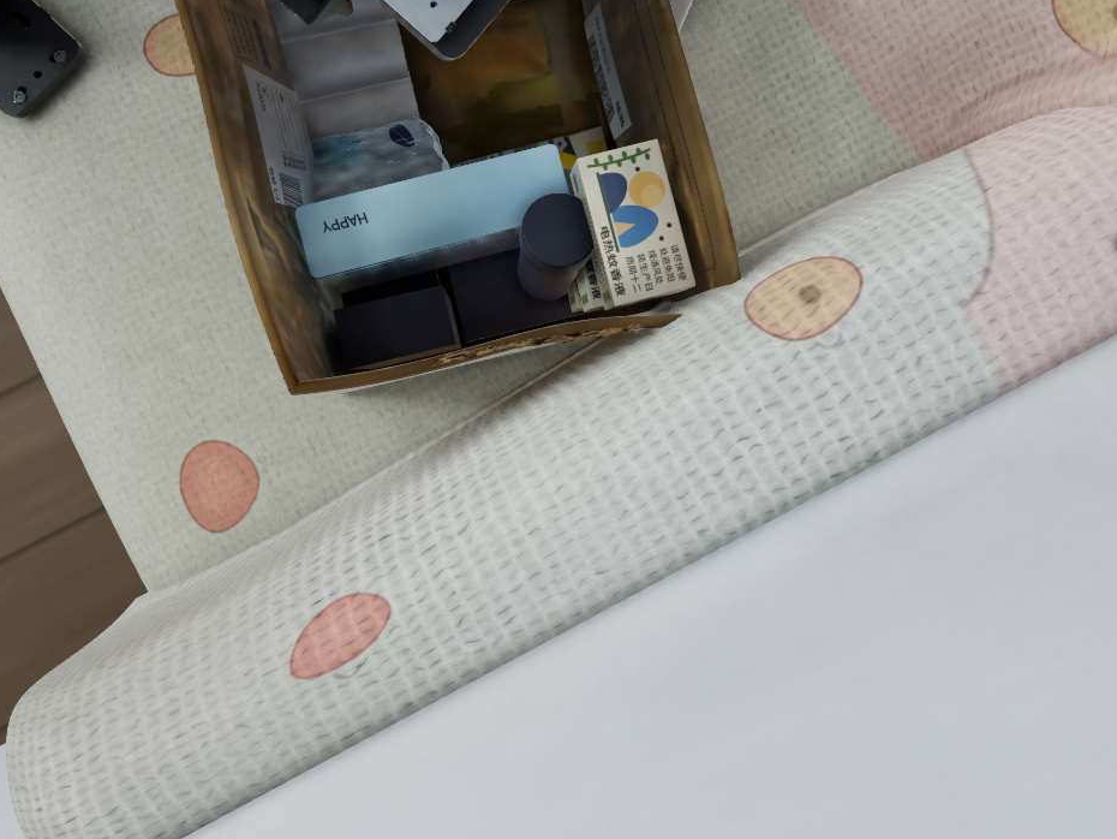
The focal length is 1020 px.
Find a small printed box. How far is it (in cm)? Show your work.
Location: (629, 257)
Endpoints: (612, 150), (651, 299)
Span in pixels = sqrt((651 - 612)^2 + (299 - 150)^2) = 154 px
Real span ≈ 8.4 cm
Depth = focal length * real span / span in pixels = 1020 * 8.4 / 154 = 55.6 cm
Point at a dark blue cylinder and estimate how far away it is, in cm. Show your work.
Location: (549, 224)
Endpoints: (520, 244), (593, 248)
Span in pixels = sqrt((593 - 520)^2 + (248 - 244)^2) = 73 px
Real span ≈ 4.1 cm
Depth = focal length * real span / span in pixels = 1020 * 4.1 / 73 = 57.3 cm
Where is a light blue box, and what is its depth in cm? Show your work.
Location: (447, 201)
Endpoints: (305, 253), (568, 187)
Span in pixels = sqrt((568 - 305)^2 + (253 - 187)^2) = 271 px
Real span ≈ 15.3 cm
Depth = focal length * real span / span in pixels = 1020 * 15.3 / 271 = 57.6 cm
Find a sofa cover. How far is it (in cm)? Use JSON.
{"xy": [248, 659], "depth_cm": 46.0}
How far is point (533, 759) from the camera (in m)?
0.34
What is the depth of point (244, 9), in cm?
59.7
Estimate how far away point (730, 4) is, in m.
0.75
